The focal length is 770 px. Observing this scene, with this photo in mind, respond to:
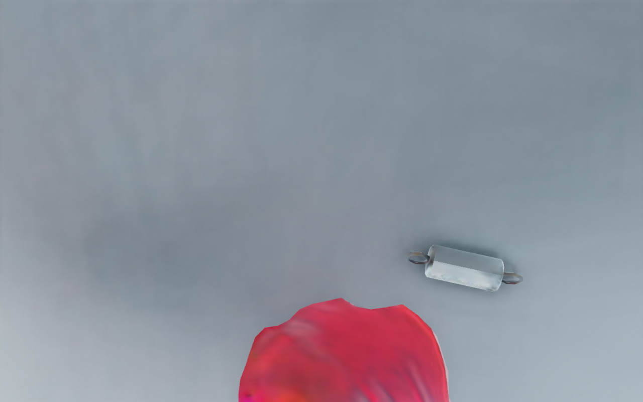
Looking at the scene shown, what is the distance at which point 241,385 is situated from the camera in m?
0.119

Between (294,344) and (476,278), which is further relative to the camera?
(476,278)

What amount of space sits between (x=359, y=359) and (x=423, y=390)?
0.012 m

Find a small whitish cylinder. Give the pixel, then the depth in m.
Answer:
(458,262), 0.164 m

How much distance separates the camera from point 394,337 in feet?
0.364

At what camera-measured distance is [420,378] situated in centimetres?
11.1

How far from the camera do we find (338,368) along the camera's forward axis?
0.120 metres

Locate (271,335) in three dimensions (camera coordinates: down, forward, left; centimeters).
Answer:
(2.0, 11.7, 0.8)

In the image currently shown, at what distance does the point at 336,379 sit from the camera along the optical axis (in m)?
0.120

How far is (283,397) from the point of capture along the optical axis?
120 mm

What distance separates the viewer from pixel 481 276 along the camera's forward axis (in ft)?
0.537

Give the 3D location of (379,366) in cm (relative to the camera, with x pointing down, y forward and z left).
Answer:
(2.5, 11.6, -0.9)

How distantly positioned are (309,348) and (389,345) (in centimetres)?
1.3

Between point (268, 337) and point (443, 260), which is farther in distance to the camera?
point (443, 260)

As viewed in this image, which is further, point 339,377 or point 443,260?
point 443,260

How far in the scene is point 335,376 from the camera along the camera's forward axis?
0.120 metres
